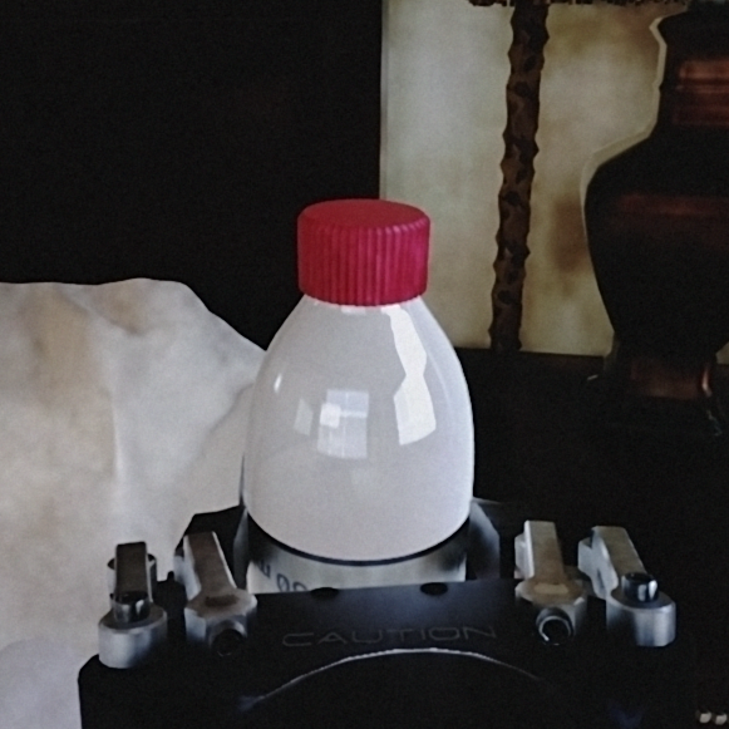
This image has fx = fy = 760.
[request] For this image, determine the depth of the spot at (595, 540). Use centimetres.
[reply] About 15.1 centimetres.
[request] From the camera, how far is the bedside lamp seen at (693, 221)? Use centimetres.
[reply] About 65.7 centimetres.
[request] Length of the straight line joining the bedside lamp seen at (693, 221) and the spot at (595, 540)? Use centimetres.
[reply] About 58.0 centimetres.
